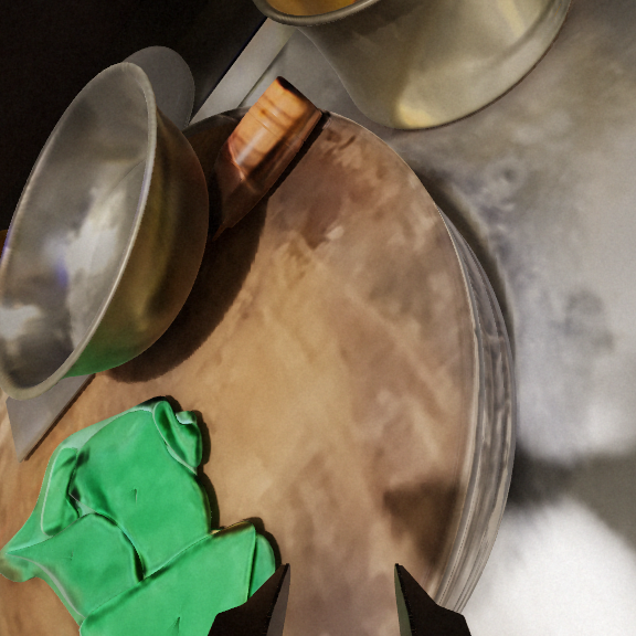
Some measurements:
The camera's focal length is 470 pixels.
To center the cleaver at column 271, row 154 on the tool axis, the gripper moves 45 mm to the left and 170 mm up.
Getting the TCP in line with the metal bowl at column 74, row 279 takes 200 mm to the left and 98 mm up.
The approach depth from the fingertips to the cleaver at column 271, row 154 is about 142 mm.
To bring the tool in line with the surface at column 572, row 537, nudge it right.
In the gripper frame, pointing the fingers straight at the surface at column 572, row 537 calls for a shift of 116 mm to the right and 38 mm down.
